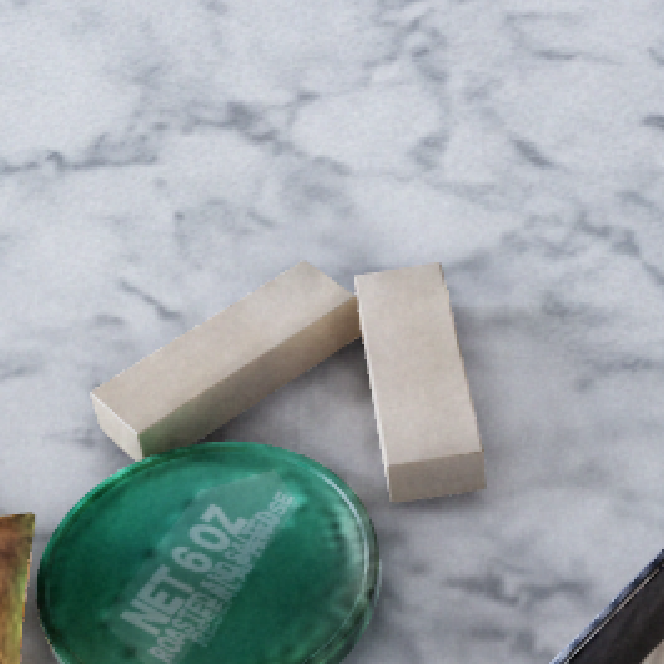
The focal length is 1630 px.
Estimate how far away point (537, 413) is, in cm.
43.5
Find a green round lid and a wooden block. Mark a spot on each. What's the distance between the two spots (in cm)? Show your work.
Green round lid: at (243, 570), depth: about 41.0 cm
Wooden block: at (250, 355), depth: about 44.7 cm
Difference in the image plane: about 5.9 cm
Depth difference = 44.7 - 41.0 = 3.7 cm
Distance = sqrt(difference in the image plane^2 + depth difference^2) = sqrt(5.9^2 + 3.7^2) = 7.0 cm
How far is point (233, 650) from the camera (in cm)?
39.4
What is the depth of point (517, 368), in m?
0.447
